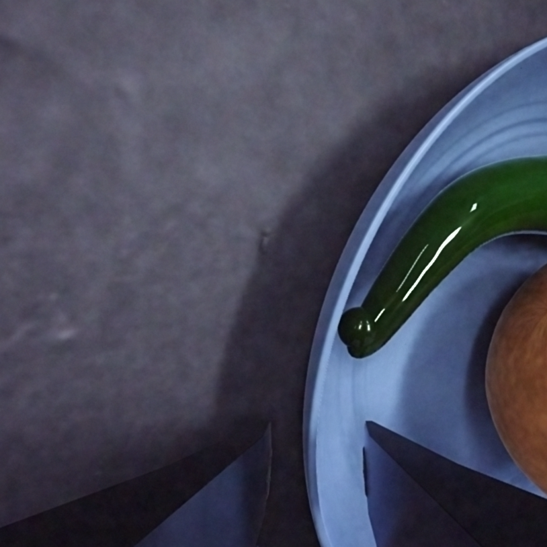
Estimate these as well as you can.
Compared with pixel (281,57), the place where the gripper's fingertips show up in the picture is lower.
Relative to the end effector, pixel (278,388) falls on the left.
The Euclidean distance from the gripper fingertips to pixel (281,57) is 3.5 inches.
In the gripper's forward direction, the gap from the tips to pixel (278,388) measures 0.8 inches.
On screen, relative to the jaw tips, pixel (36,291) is higher.
